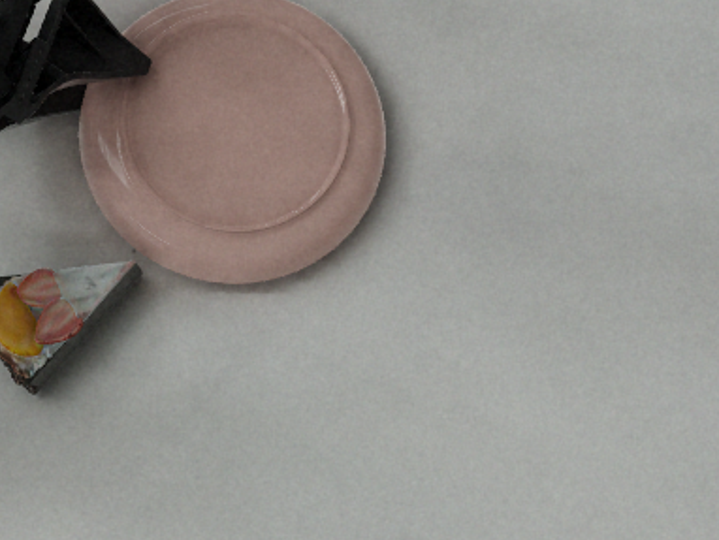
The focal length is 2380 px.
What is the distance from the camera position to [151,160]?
1.505m

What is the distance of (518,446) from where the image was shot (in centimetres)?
151.1

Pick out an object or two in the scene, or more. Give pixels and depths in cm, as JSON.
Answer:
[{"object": "pink plate", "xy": [238, 136], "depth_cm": 151.5}]

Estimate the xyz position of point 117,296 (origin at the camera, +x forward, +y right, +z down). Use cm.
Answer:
(151.6, -15.4, 1.7)

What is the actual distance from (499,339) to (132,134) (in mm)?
268

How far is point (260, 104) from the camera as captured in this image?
152.2cm

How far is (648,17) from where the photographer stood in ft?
5.171

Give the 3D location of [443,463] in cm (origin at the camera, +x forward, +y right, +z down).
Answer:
(150.8, 5.3, 12.3)

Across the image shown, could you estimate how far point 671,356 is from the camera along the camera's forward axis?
152.6cm

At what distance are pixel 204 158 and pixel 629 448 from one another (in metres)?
0.327

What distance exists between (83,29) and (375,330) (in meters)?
0.266

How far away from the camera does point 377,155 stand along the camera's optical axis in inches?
60.29

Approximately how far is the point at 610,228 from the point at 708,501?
0.612 ft

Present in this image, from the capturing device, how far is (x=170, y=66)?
4.993 feet

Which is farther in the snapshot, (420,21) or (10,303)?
(420,21)

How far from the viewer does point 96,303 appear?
1.486 metres
